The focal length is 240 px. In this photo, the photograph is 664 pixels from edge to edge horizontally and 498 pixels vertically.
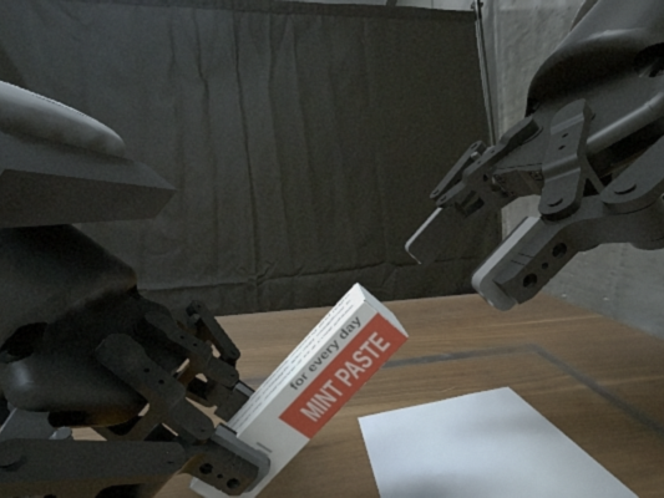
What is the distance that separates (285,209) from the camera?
731 mm

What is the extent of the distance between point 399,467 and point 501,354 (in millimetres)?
274

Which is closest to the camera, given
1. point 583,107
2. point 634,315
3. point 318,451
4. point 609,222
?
point 609,222

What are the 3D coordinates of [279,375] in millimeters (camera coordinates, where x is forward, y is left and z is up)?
(144, 30, -74)

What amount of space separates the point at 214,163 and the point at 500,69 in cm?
94.9

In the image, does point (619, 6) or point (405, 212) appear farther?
point (405, 212)

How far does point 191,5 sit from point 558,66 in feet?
2.875

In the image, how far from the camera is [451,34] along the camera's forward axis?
0.730 meters

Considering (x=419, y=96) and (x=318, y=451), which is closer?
(x=318, y=451)

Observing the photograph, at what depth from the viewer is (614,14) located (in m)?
0.104

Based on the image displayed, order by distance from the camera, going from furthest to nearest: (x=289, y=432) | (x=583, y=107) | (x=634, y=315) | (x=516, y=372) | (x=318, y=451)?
(x=634, y=315) > (x=516, y=372) > (x=318, y=451) > (x=289, y=432) > (x=583, y=107)

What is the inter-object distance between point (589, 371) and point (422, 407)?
26.9cm

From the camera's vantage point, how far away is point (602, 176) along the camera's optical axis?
105 millimetres

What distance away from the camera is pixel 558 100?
13.3 cm

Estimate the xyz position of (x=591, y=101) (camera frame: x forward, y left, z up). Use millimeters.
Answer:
(115, -130, 74)

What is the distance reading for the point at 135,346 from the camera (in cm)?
12.4

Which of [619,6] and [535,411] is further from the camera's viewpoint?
[535,411]

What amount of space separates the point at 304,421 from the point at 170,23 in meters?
0.931

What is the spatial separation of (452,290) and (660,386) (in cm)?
46.4

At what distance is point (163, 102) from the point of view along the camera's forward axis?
69.2cm

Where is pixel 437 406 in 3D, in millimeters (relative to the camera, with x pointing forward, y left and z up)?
(308, -139, -205)

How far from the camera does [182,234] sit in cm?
72.8

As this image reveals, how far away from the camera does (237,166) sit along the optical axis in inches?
28.39
